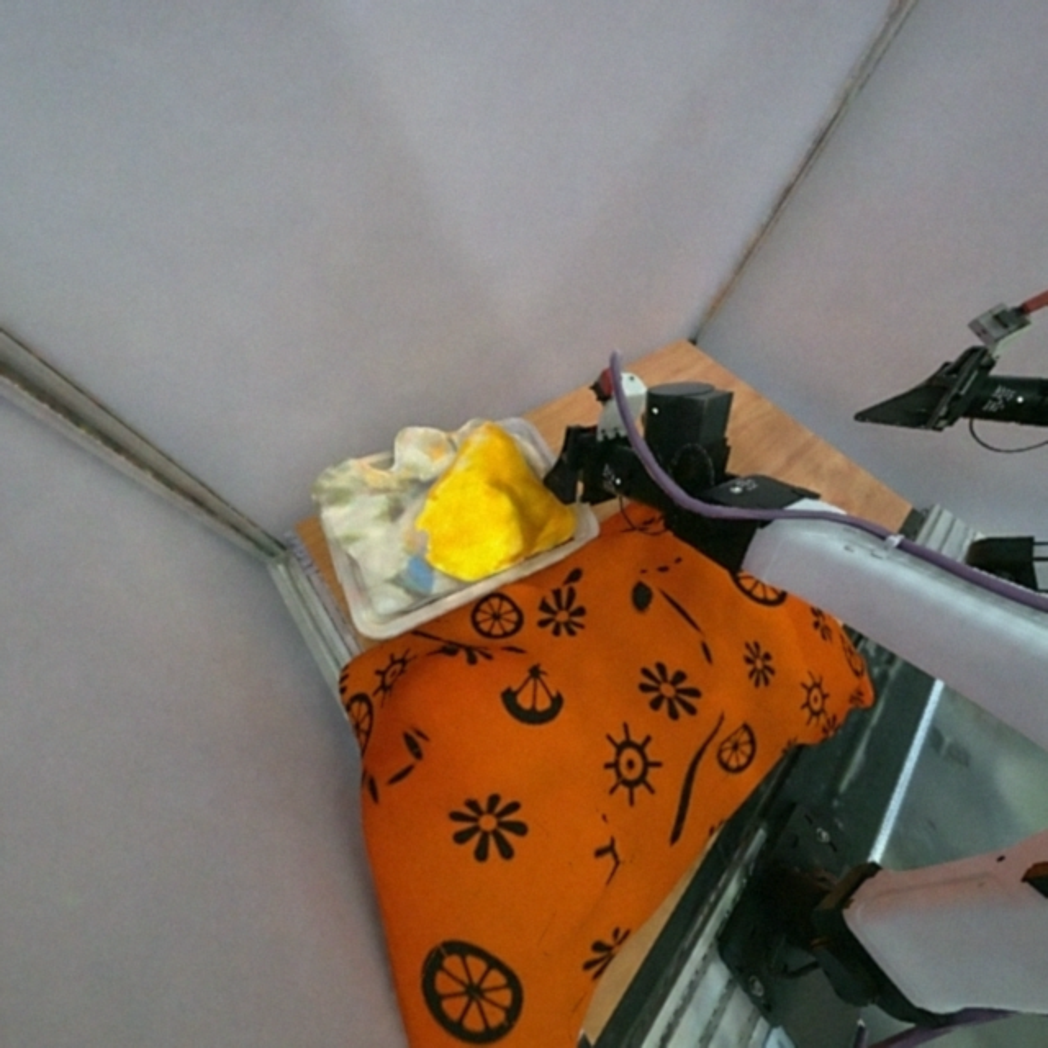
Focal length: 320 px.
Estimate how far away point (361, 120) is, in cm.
26.2
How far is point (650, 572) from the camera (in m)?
0.406
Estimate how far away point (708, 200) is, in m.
0.588
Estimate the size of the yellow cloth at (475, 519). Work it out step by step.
Real span ≈ 18.7 cm
Endpoints: (427, 559), (530, 476)
Span in the image = √((530 − 427)² + (559 − 476)²) = 132 px
